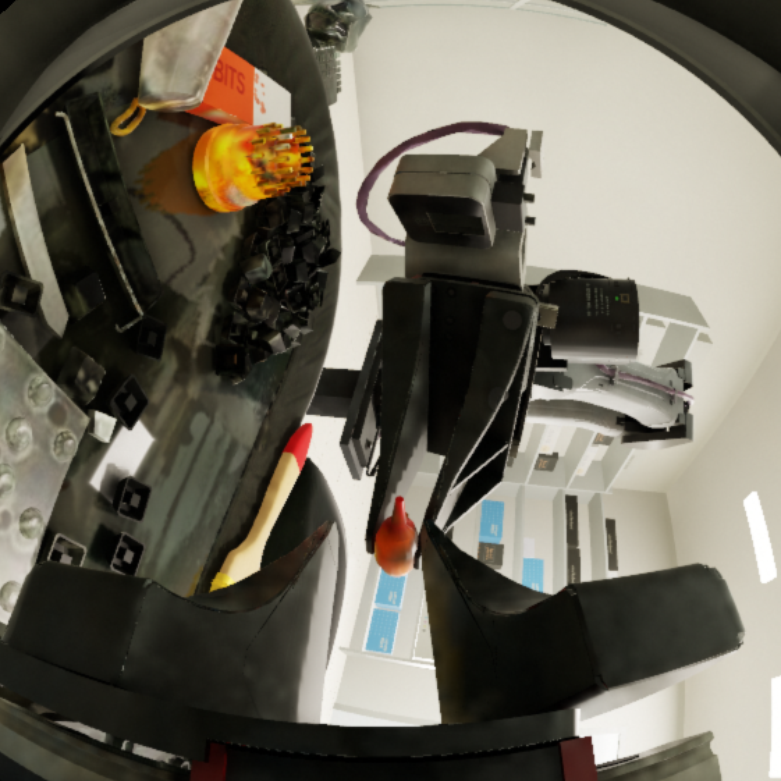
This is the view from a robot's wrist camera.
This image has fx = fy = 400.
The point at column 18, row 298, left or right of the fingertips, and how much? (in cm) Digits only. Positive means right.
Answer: -11.0
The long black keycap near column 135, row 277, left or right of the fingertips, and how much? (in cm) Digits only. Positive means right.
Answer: -10.4
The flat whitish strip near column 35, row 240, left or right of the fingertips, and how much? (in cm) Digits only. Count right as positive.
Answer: -11.2
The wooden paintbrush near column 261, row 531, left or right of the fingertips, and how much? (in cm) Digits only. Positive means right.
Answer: -8.9
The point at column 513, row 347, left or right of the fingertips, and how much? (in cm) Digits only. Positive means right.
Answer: 5.6
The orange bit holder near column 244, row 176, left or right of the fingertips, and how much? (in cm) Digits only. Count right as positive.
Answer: -6.6
